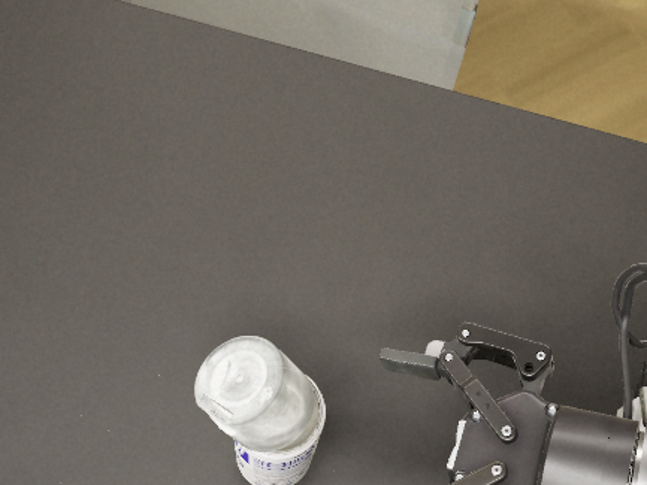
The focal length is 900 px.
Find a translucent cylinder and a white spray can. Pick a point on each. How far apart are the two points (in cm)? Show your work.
Translucent cylinder: pixel (274, 414), depth ≈ 53.2 cm
White spray can: pixel (292, 464), depth ≈ 60.8 cm
Offset across the image ≈ 4.7 cm
Depth offset = 60.8 − 53.2 = 7.6 cm
Straight-line distance = √(offset across the image² + depth offset²) = √(4.7² + 7.6²) = 8.9 cm
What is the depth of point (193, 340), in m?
0.749
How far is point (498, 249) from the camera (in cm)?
83.7
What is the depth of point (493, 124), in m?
0.885
